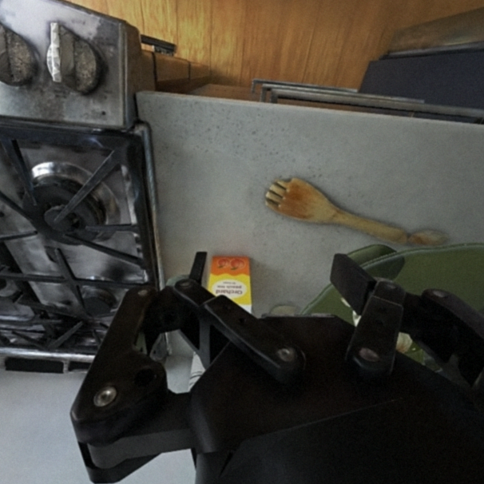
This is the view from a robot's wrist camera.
Question: Gripper needs to face the drawer at [297, 95]. What's the shift across and up/down?
Answer: Right 7.5 cm; up 14.8 cm

Question: Should the TCP slide left or right to align with the stovetop at [125, 146]?
Answer: Left

Question: Say the move that gets the fingers lined up with the point at [450, 110].
Answer: Right 30.2 cm; up 12.8 cm

Question: Are the gripper fingertips closer than 40 cm to the wooden utensil at [312, 204]? (Y/N)
Answer: Y

Question: If we only count the gripper's forward direction, how far is the stovetop at [125, 146] from the fingertips?
Answer: 13.5 cm

Question: Say how far the tool tip is from the point at [162, 151].
Answer: 22.8 cm

Question: How far above or below the gripper's pointing line is the range knob at [15, 61] in the wrist camera image?
Answer: Up 16.1 cm

Question: Give the lateral move that would center the gripper on the range knob at [15, 61].
Answer: Left 25.0 cm

